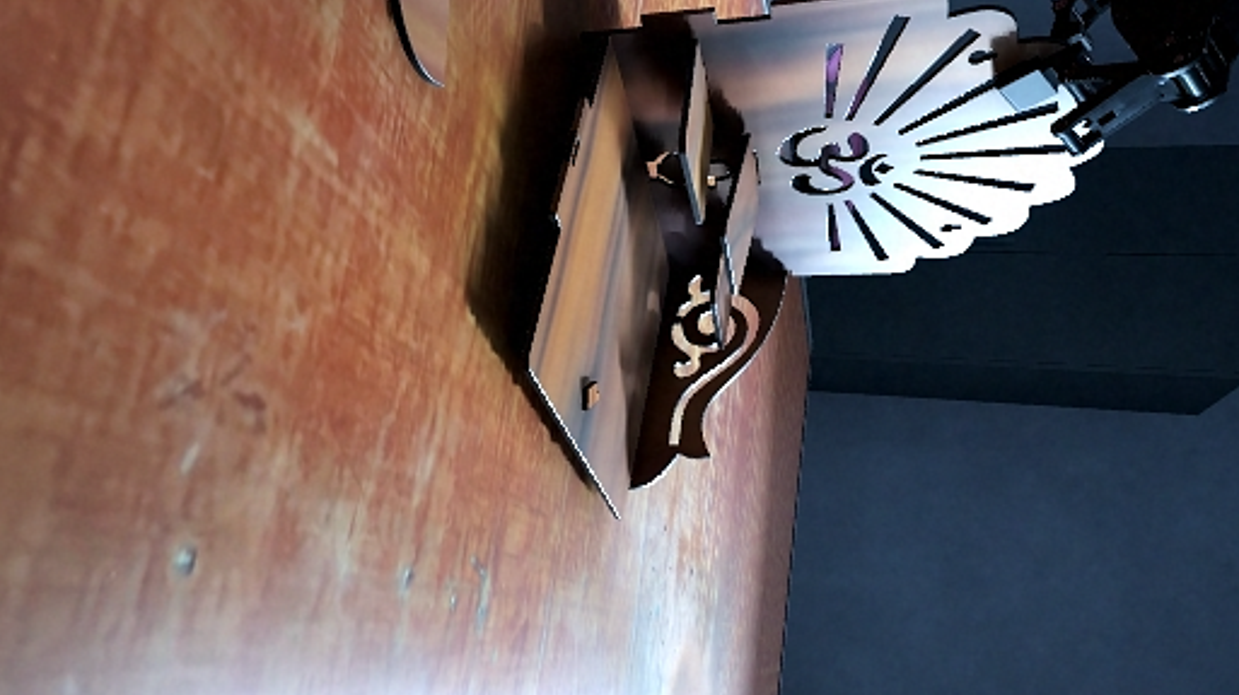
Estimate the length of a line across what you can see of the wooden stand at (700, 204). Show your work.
Real span ≈ 22.3 cm
Endpoints: (526, 332), (968, 7)
Span in pixels = √((968 - 526)² + (332 - 7)²) = 549 px
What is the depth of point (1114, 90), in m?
0.330
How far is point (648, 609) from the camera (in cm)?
62.4
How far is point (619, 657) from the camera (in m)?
0.555
